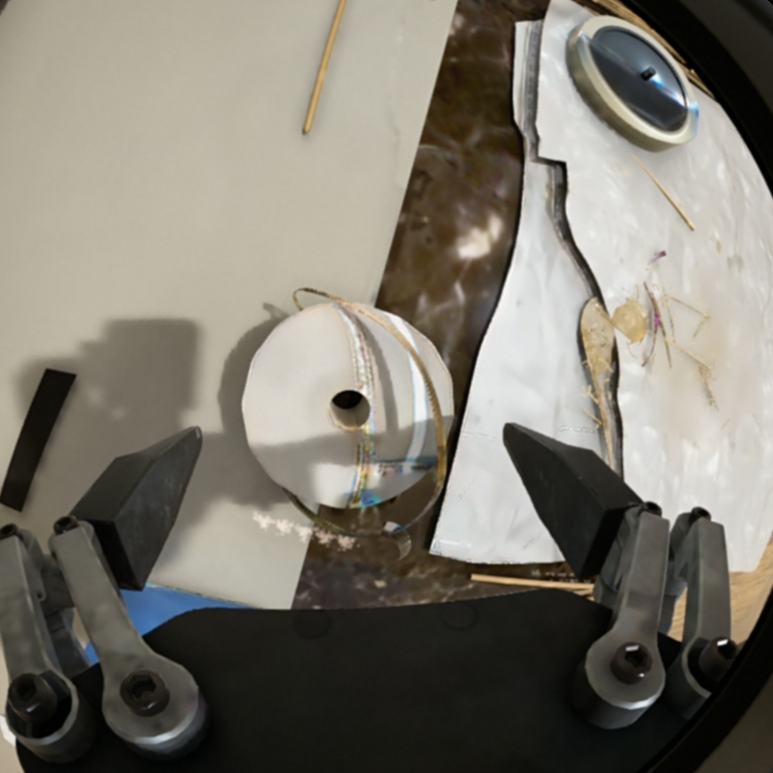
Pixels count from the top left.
To face the bamboo stick at (322, 63) head-on, the hand should translate 1 centimetre to the left and 16 centimetres up.
The off-center distance of the pale yellow plant scrap at (628, 313) from the gripper centerline is 15 centimetres to the right.
For the arm to point straight at the pale yellow plant scrap at (628, 313), its up/down shift in the gripper's own frame is 4 centimetres up.
Checking the spot at (521, 192) against the black strip at (35, 442), the one nearer my gripper is the spot at (521, 192).
